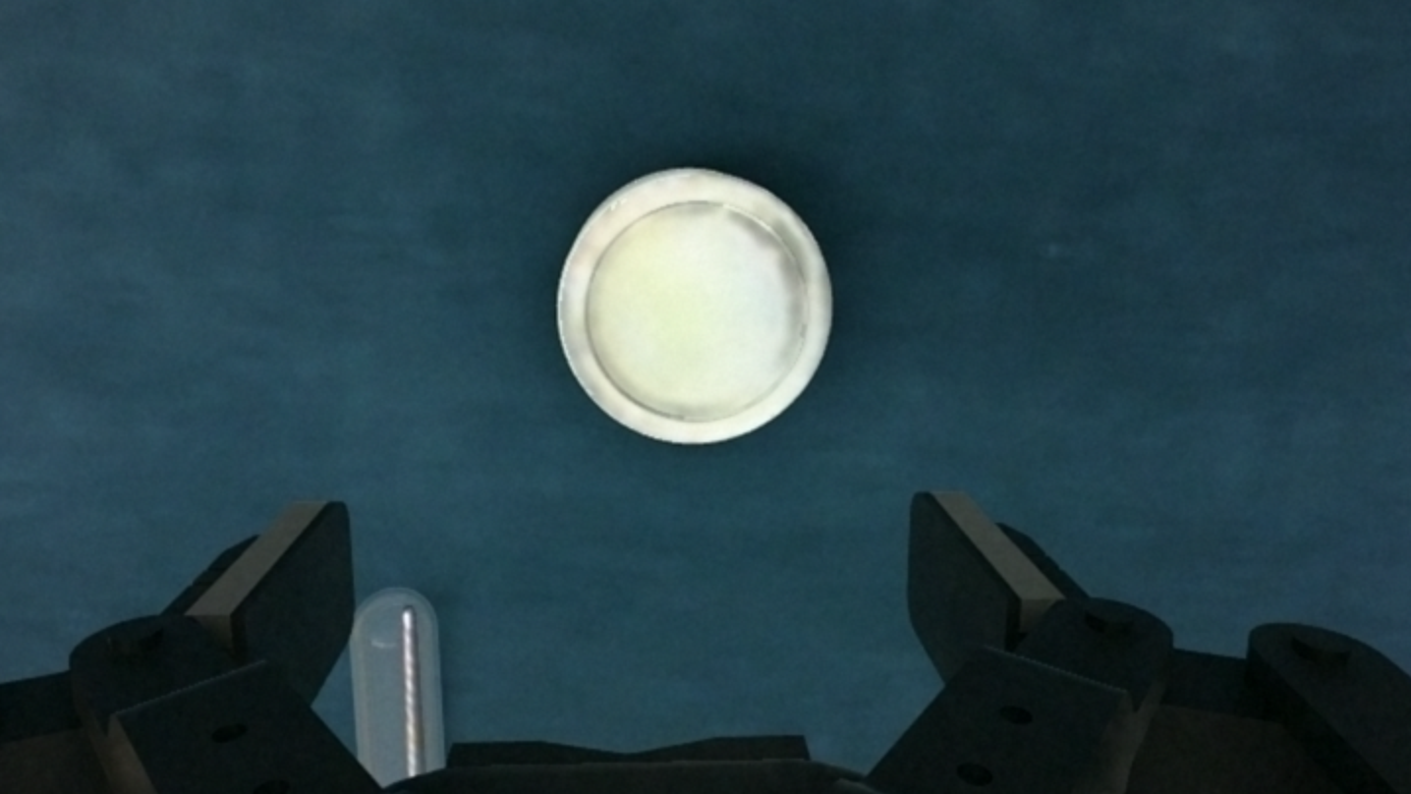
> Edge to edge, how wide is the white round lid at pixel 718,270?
about 0.058 m
